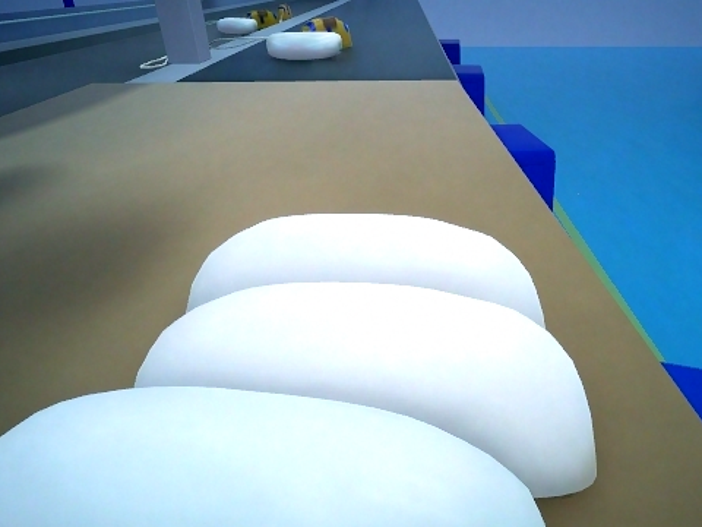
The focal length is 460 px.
Q: Range to point (x=68, y=283), in centimetres? Leave out the unit.
A: 16.4
Q: Range to point (x=356, y=240), in centimetres? Leave out the unit.
A: 10.6
Q: Range to point (x=421, y=340), in centimetres? Leave out the unit.
A: 7.8
Q: Range to point (x=366, y=309), in centimetres? Leave out the unit.
A: 8.1
Q: Range to point (x=500, y=207), in centimetres? Leave out the unit.
A: 20.2
